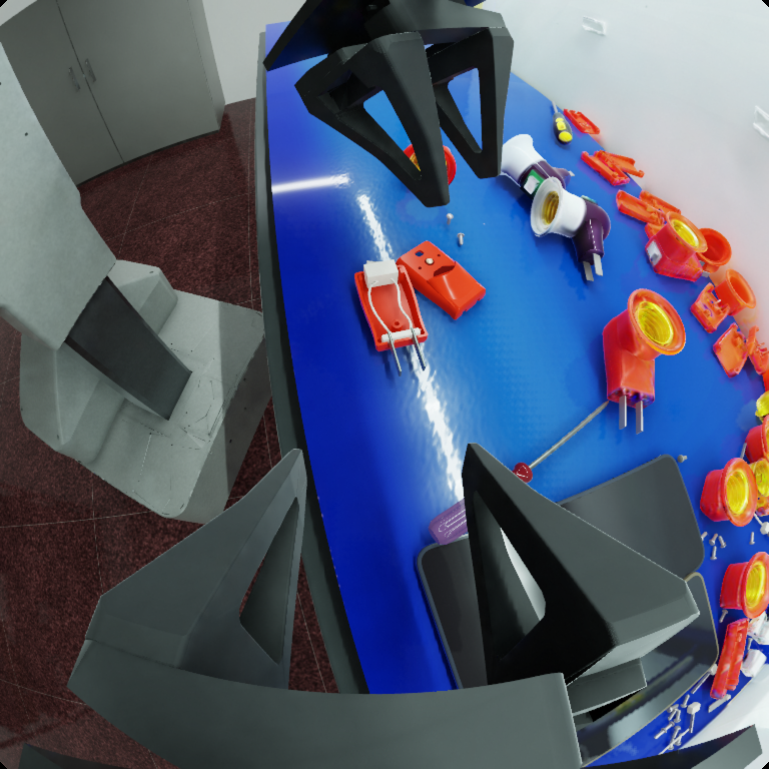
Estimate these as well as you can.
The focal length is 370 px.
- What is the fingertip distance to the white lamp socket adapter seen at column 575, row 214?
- approx 22.2 cm
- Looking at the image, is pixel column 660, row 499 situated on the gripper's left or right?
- For pixel column 660, row 499, it's right.
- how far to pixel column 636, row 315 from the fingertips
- Pixel column 636, row 315 is 16.8 cm away.
